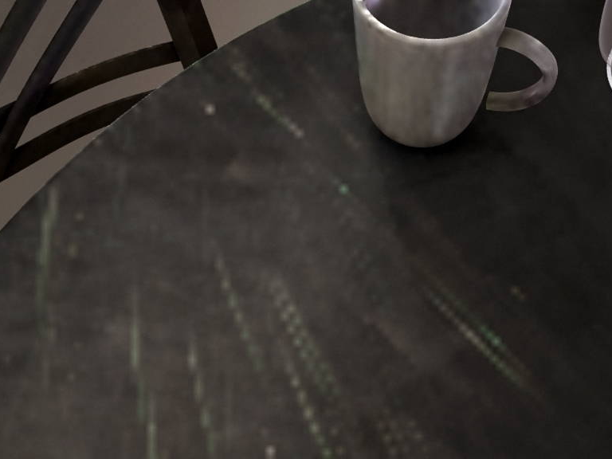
straight-line distance point (1, 66) to the grey mug near (438, 83): 0.329 meters
the chair near (4, 163) camera range: 0.579 meters
estimated depth of the grey mug near (438, 83): 0.398 meters
more remote of point (407, 229) and point (1, 66): point (1, 66)
estimated 3D distance, point (452, 186) to the chair near (4, 163): 0.346 meters
distance camera to point (552, 164): 0.461 meters
point (116, 233) distance from lens: 0.457 meters
